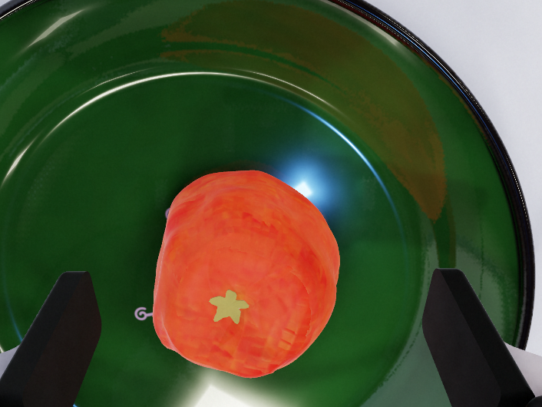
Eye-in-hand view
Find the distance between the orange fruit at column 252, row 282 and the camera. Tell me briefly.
The orange fruit at column 252, row 282 lies at roughly 12.7cm from the camera.
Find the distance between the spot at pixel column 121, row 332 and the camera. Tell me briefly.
The spot at pixel column 121, row 332 lies at roughly 18.9cm from the camera.
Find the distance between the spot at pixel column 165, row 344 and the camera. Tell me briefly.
The spot at pixel column 165, row 344 lies at roughly 14.3cm from the camera.
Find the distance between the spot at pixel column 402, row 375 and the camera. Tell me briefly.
The spot at pixel column 402, row 375 lies at roughly 19.0cm from the camera.
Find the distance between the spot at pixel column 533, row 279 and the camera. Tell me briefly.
The spot at pixel column 533, row 279 lies at roughly 15.3cm from the camera.
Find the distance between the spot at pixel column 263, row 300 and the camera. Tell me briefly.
The spot at pixel column 263, row 300 lies at roughly 13.0cm from the camera.
